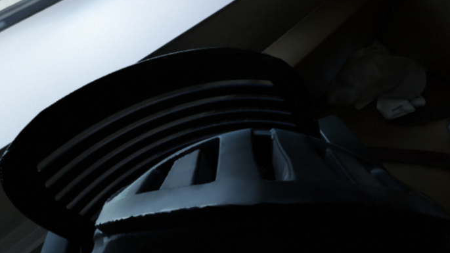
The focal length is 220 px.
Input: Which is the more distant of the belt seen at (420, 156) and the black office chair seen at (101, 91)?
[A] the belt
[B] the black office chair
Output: A
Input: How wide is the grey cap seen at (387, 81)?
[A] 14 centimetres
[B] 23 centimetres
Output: A
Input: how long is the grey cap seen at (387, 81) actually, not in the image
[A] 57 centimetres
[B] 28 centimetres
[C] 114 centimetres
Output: B
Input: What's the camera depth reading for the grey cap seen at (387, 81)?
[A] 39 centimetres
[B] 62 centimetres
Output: B
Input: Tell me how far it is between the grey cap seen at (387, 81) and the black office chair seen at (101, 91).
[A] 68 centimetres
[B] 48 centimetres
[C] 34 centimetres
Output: A
